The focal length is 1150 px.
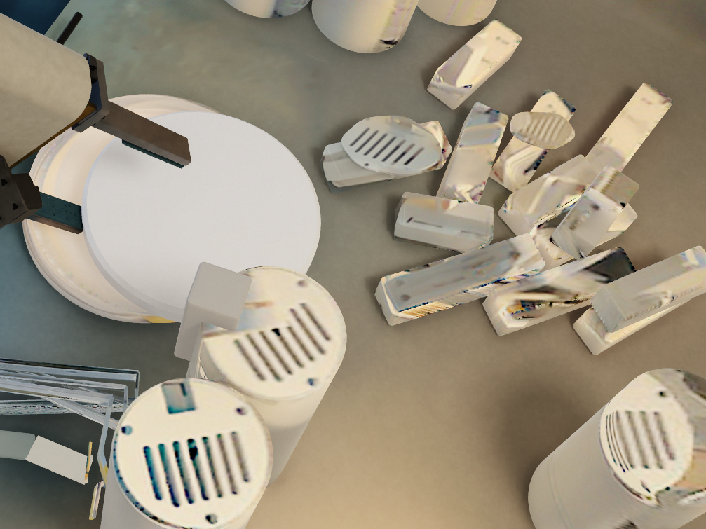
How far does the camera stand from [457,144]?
0.931m

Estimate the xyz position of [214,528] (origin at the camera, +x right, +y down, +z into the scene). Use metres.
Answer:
(-0.069, 0.131, 0.570)

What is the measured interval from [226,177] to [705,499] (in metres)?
0.391

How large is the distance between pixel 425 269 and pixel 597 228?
13.5 cm

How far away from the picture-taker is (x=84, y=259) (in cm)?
80.8

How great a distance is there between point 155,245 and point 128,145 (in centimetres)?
9.9

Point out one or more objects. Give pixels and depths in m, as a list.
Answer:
- cream rectangular block (474, 163): 0.908 m
- white slotted cylinder (170, 522): 0.566 m
- beige ridged disc (525, 128): 0.931 m

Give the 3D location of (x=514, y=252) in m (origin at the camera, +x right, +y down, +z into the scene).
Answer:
(0.123, -0.009, 0.877)

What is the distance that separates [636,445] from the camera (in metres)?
0.683

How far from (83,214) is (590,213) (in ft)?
1.228

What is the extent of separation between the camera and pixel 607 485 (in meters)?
0.705

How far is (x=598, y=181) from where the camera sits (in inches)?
35.05

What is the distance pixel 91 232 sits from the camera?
0.789 meters

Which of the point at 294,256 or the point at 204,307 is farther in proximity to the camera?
the point at 294,256

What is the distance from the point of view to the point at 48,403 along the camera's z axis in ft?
2.455

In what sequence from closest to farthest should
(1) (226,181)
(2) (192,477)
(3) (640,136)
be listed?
(2) (192,477), (1) (226,181), (3) (640,136)

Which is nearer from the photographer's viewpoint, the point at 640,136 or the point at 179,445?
the point at 179,445

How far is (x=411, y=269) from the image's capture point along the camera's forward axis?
85.0cm
